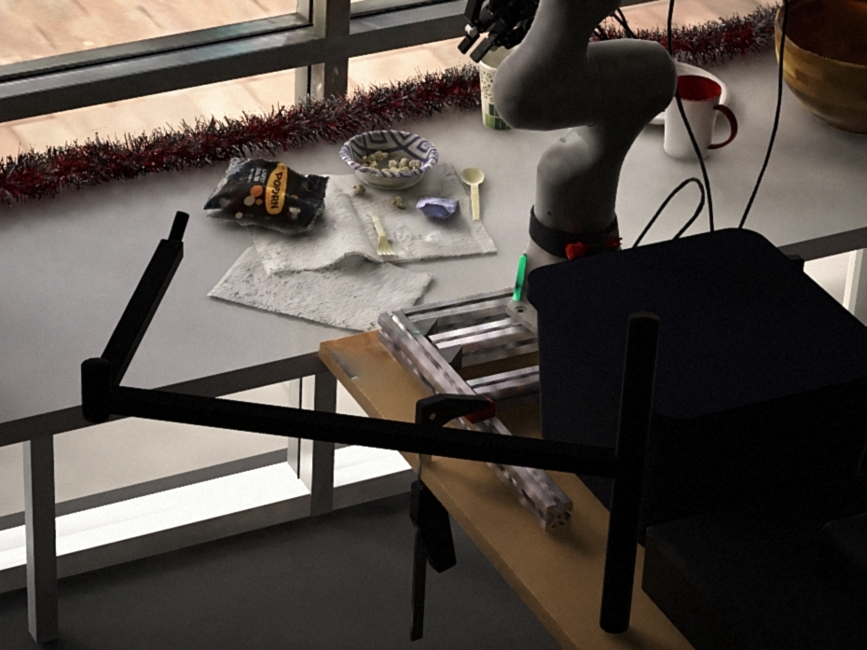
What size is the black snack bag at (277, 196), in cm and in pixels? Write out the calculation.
Real span ≈ 16.3 cm
Opposite edges: (218, 185), (325, 206)
Span in the image = √((325 - 218)² + (206 - 185)²) = 109 px
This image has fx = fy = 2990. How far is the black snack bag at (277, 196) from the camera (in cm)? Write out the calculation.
Distance = focal length · real span / span in the image = 2990 · 16.3 / 109 = 447.1 cm
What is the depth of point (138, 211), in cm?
448.8
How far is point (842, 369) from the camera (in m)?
3.691
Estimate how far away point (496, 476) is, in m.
3.870
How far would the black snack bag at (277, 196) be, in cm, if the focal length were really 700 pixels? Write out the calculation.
Distance = focal length · real span / span in the image = 700 · 16.3 / 109 = 104.7 cm
